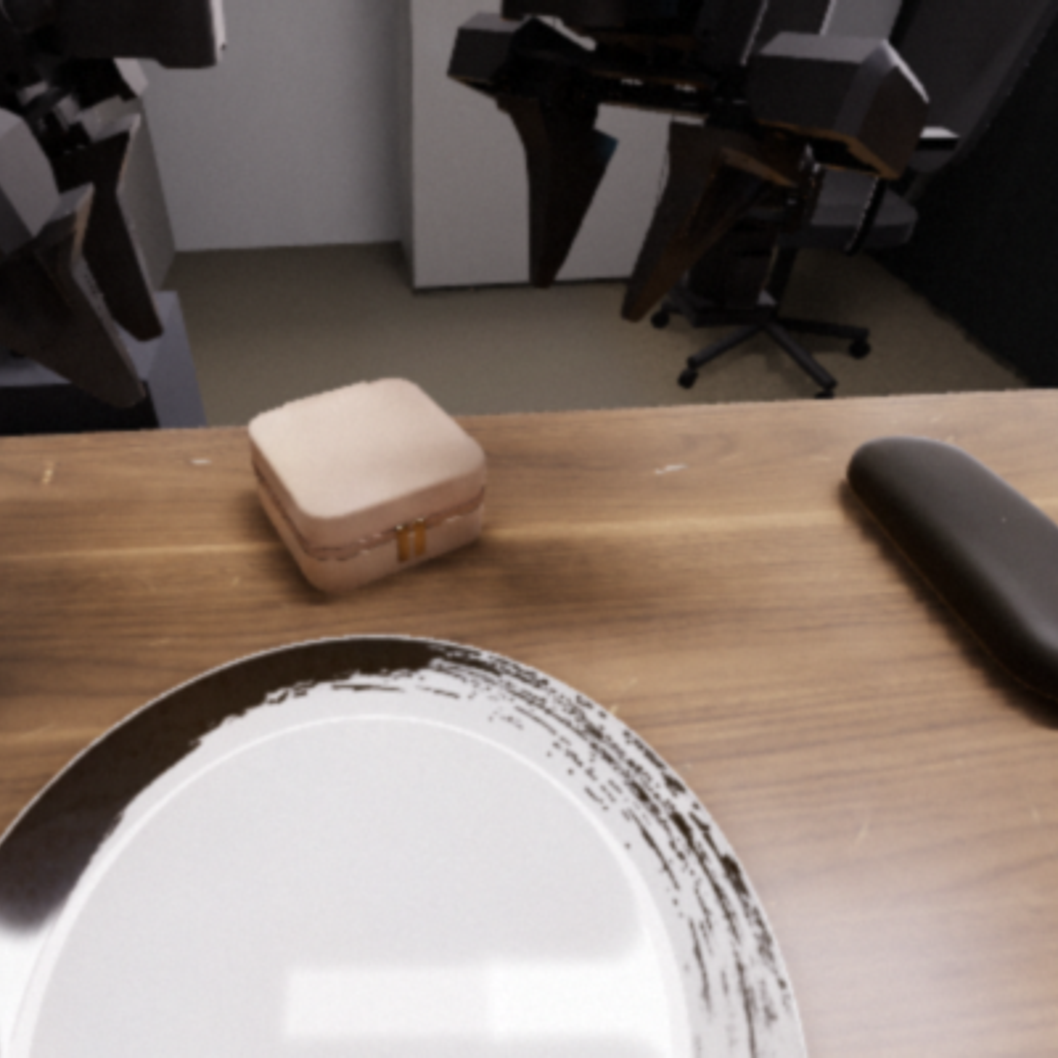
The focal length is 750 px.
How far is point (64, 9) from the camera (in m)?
0.20
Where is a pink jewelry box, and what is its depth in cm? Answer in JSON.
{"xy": [374, 509], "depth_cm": 34.0}
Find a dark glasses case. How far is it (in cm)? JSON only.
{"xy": [982, 522], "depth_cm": 35.1}
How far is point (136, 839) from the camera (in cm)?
26.9
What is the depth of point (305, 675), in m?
0.31
